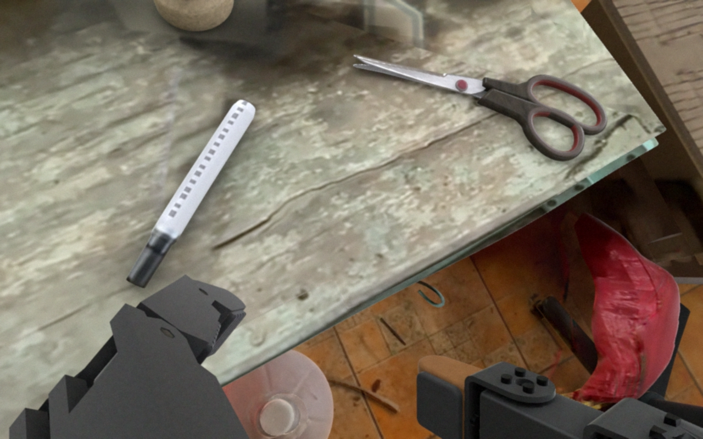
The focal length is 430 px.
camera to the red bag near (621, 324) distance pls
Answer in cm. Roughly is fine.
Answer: 88 cm.
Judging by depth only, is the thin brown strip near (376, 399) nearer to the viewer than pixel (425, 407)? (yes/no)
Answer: No.
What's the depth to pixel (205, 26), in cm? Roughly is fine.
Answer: 31 cm.
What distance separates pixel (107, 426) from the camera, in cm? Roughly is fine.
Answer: 7 cm.
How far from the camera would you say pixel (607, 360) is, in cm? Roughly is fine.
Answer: 86 cm.
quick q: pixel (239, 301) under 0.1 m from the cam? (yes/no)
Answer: No.
